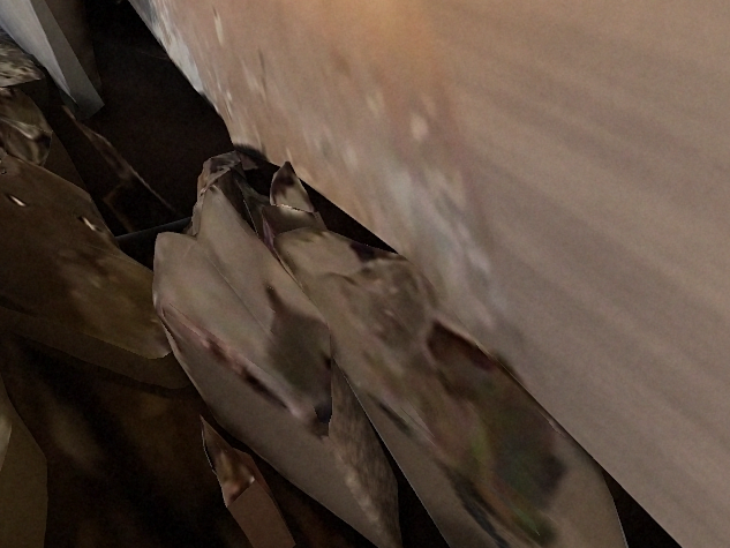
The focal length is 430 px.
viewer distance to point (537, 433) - 15.1 centimetres.
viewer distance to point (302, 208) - 23.0 centimetres.
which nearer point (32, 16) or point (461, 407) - Point (461, 407).
